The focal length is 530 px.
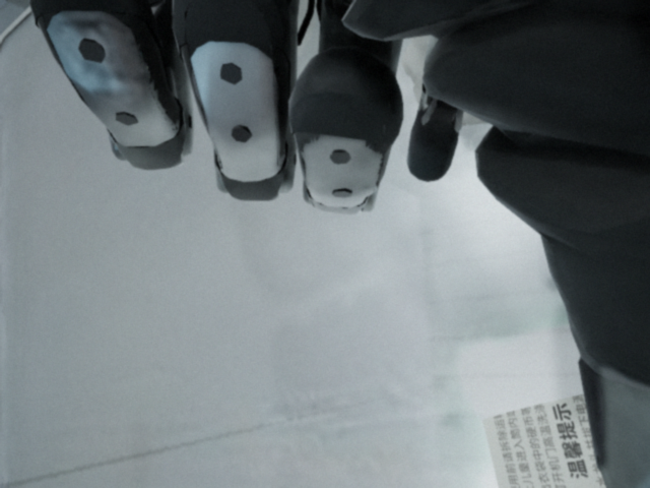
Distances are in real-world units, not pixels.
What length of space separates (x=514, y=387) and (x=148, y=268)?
230mm

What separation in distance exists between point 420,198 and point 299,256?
71 millimetres

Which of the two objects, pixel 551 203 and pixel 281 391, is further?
pixel 281 391

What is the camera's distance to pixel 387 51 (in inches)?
3.44

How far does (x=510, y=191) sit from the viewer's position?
0.036m

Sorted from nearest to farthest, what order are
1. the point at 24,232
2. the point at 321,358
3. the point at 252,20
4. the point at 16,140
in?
the point at 252,20
the point at 321,358
the point at 24,232
the point at 16,140

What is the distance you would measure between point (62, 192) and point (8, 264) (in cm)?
8.9

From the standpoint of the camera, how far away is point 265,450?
0.867 feet

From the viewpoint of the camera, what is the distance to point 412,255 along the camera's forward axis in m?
0.233

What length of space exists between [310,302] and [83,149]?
0.242m

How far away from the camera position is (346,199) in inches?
3.08

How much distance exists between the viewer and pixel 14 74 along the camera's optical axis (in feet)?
1.568

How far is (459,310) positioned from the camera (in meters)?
0.218

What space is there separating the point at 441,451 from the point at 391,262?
0.082 metres

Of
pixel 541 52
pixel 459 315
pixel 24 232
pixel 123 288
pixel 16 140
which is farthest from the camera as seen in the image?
pixel 16 140

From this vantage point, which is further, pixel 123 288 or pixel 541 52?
pixel 123 288

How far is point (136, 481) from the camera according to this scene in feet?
1.031

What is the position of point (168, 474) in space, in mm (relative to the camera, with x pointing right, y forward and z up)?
(-89, 300, -131)

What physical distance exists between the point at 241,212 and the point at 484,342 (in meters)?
0.151

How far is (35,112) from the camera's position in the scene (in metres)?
0.447

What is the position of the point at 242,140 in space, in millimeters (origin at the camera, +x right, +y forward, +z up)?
(-11, 69, 13)

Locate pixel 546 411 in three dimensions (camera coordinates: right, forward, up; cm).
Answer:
(8.2, 19.5, -6.2)

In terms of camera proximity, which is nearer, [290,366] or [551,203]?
[551,203]
